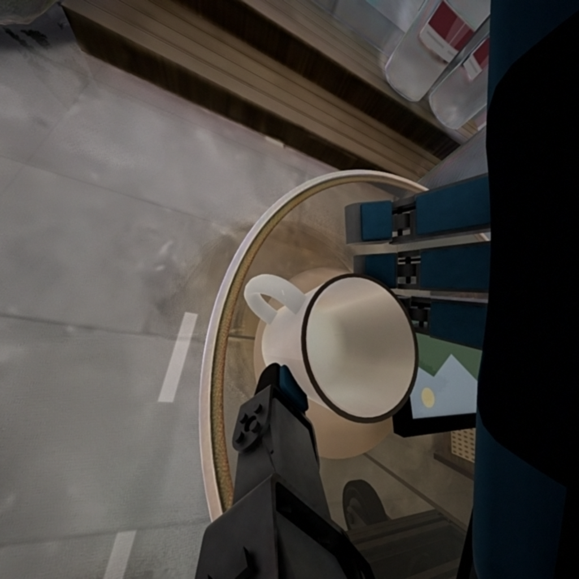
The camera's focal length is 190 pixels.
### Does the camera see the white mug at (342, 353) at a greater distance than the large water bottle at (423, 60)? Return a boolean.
False

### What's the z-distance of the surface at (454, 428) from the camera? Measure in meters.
About 0.222 metres.

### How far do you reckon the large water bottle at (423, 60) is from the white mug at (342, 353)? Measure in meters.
About 1.408 metres.

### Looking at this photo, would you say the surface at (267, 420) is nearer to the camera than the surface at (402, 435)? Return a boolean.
True

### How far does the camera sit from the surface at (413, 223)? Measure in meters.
About 0.120 metres.

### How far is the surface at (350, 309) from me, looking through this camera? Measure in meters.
About 0.160 metres.

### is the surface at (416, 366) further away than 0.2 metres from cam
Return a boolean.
False

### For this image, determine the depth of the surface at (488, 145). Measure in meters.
About 0.011 metres.

